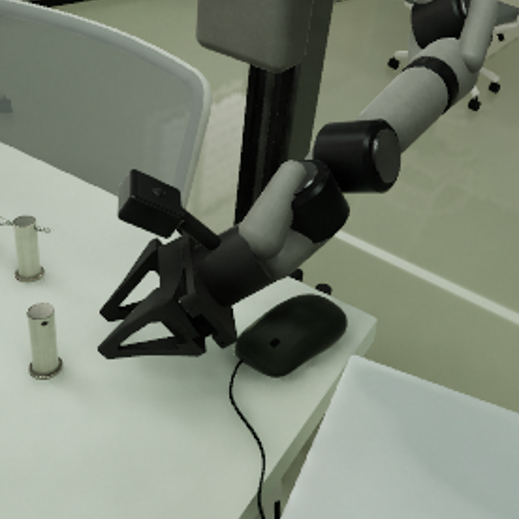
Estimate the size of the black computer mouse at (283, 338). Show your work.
Real span: about 10.4 cm
Edges: (246, 364), (336, 304)
Span in pixels = sqrt((336 - 246)^2 + (364 - 304)^2) = 108 px
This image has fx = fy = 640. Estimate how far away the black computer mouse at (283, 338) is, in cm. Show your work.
Depth = focal length * real span / span in pixels = 640 * 10.4 / 108 = 61.6 cm
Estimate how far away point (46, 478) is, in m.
0.455
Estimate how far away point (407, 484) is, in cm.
31.2
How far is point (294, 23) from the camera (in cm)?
95.7
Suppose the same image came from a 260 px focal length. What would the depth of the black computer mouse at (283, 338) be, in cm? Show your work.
Depth = focal length * real span / span in pixels = 260 * 10.4 / 108 = 25.0 cm
